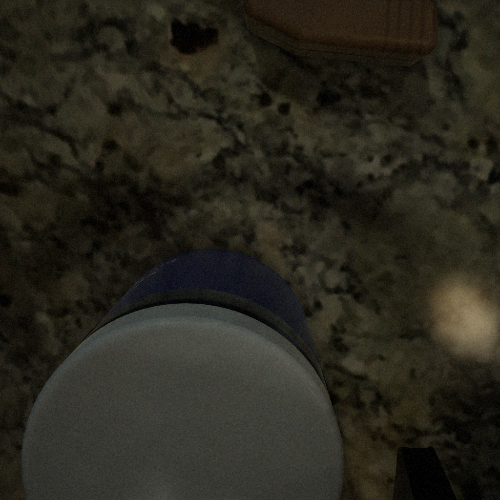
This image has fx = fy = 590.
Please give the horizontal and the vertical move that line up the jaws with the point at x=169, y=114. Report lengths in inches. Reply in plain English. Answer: 0.5 in to the left and 2.5 in up, then it's aligned.
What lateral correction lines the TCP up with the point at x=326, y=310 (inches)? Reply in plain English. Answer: It comes to 1.5 in to the right.
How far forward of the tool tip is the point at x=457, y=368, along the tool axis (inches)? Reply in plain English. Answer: I'd say 2.5 in.
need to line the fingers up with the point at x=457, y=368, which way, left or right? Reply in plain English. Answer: I'd say right.
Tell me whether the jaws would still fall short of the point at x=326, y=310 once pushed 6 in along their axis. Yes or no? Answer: no
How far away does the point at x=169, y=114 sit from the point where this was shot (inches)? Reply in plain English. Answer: 7.4 in from the camera.
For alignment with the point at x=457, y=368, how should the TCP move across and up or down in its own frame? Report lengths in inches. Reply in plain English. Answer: The alignment correction needed for the point at x=457, y=368 in the gripper's frame is 3.3 in to the right and 0.8 in down.
